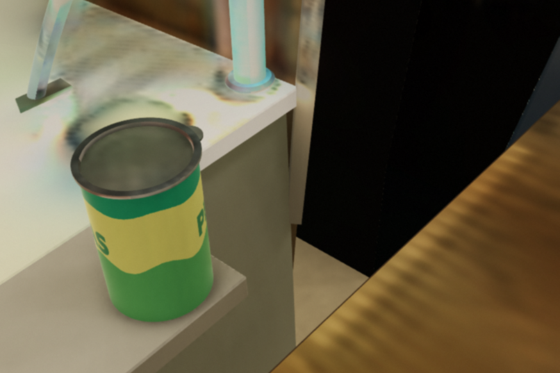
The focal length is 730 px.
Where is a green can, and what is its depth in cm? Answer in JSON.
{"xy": [159, 175], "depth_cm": 31.4}
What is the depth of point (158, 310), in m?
0.352
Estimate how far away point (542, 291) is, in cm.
13.0
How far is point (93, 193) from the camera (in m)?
0.307
